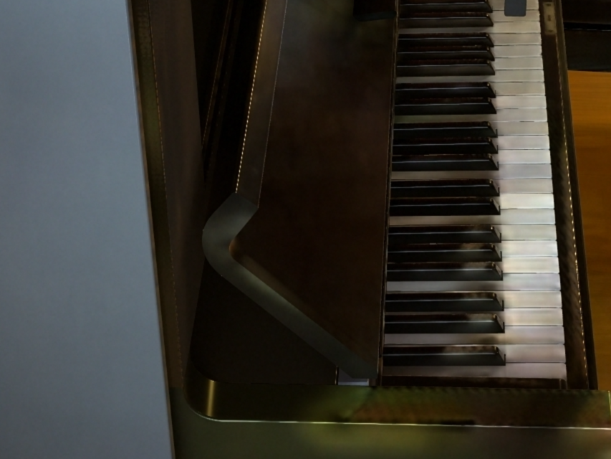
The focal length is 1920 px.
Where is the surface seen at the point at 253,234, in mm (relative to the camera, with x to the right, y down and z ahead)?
(-38, 4, 1410)

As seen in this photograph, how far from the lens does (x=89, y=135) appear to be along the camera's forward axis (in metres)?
1.22

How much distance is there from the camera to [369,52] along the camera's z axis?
175.5cm

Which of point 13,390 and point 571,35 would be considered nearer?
point 13,390

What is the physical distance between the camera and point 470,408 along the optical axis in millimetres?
1405

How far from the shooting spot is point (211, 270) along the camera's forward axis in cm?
154.9

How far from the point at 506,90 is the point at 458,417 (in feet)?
1.81

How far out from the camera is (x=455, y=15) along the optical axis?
77.64 inches

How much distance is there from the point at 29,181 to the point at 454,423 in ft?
1.20

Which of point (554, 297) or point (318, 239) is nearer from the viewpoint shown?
point (318, 239)

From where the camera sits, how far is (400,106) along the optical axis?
6.043 ft

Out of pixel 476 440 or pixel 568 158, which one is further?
pixel 568 158

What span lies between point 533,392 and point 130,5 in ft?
1.47

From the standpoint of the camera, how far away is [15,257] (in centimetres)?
128.5

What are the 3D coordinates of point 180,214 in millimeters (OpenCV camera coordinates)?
(-87, -10, 1343)

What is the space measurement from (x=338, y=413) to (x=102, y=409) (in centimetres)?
17.3

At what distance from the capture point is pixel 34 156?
4.056ft
